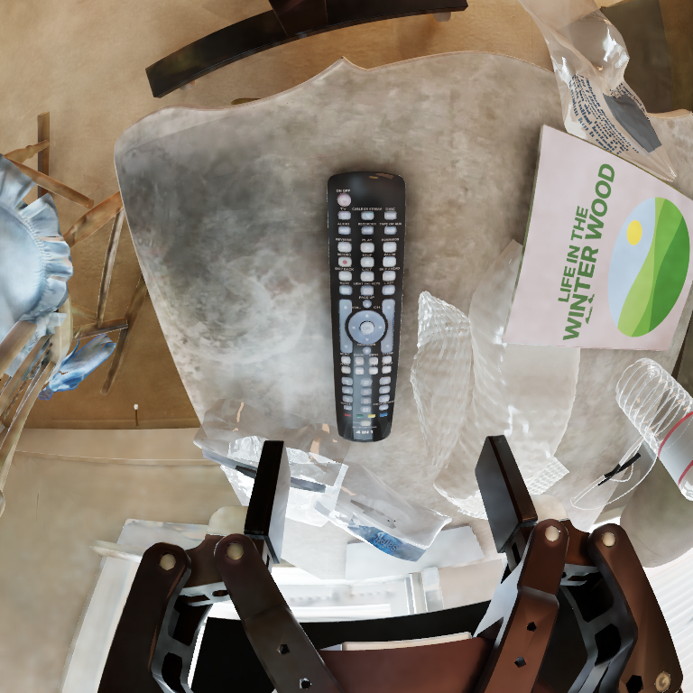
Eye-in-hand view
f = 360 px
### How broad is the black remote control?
About 4.8cm, judging by the image.

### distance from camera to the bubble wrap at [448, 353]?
That's 25.4cm.

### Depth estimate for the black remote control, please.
About 21.2cm.

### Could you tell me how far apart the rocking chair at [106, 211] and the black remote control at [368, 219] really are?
I'd say 52.5cm.

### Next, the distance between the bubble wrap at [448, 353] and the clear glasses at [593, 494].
Approximately 36.2cm.

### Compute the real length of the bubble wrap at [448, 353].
Somewhere around 11.6cm.

